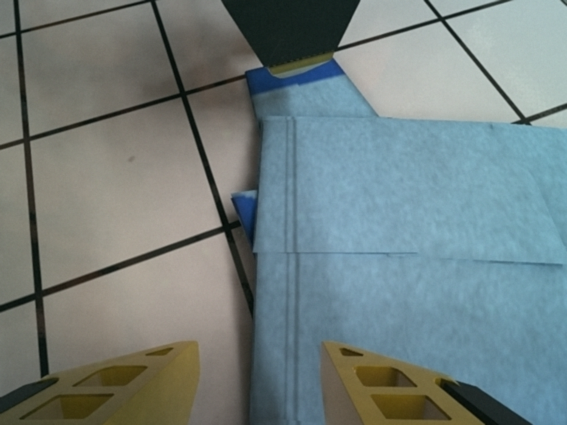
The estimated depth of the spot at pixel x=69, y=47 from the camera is 7.8 inches.
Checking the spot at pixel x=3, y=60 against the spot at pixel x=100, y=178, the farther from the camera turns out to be the spot at pixel x=3, y=60.
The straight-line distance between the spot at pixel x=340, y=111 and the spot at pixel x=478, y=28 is 5.3 inches.
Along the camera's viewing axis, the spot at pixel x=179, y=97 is 7.2 inches out.
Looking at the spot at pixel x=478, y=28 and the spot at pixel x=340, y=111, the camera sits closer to the spot at pixel x=340, y=111.
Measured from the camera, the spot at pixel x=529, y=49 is 7.8 inches away.
